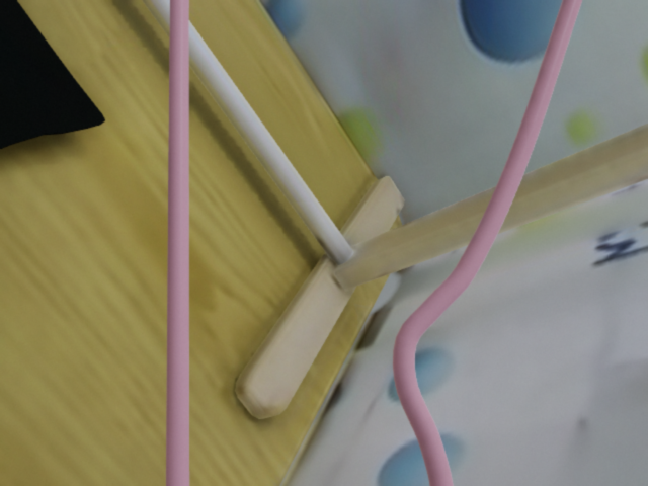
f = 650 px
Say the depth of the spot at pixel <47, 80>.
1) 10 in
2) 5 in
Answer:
1)
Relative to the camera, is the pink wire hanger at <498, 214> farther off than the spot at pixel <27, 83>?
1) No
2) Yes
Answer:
1)
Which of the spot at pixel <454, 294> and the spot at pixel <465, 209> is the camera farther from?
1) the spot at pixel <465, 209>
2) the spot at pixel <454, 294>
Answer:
1)
